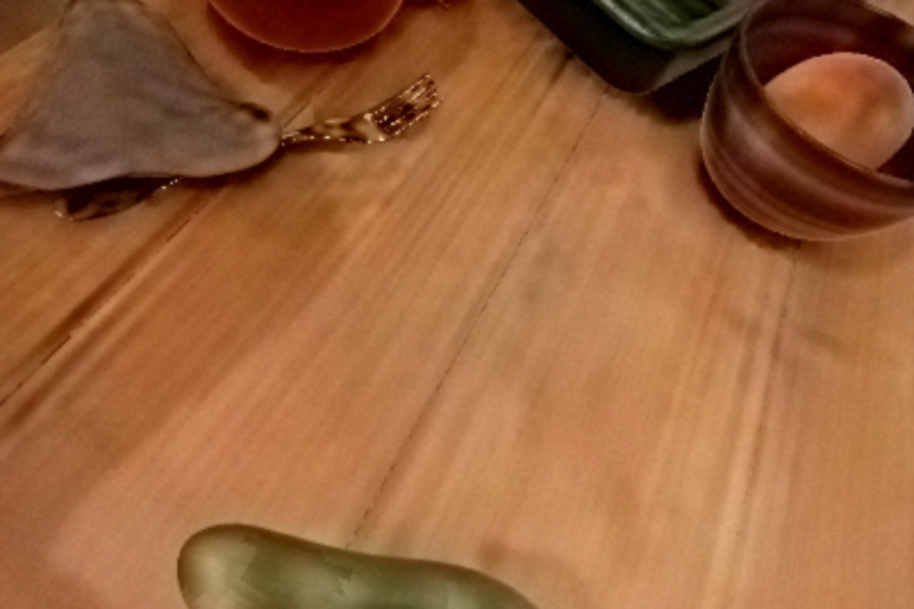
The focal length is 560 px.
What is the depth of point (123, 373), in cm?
23.3
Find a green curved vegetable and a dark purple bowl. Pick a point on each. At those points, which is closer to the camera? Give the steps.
Green curved vegetable: at (239, 596), depth ≈ 6.2 cm
Dark purple bowl: at (796, 185), depth ≈ 26.9 cm
Compare the depths: 6.2 < 26.9
Answer: green curved vegetable
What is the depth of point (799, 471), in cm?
26.6
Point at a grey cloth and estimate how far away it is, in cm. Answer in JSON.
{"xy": [126, 73], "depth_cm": 29.0}
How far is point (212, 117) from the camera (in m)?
0.28
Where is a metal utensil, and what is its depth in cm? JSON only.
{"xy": [355, 132], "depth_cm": 31.1}
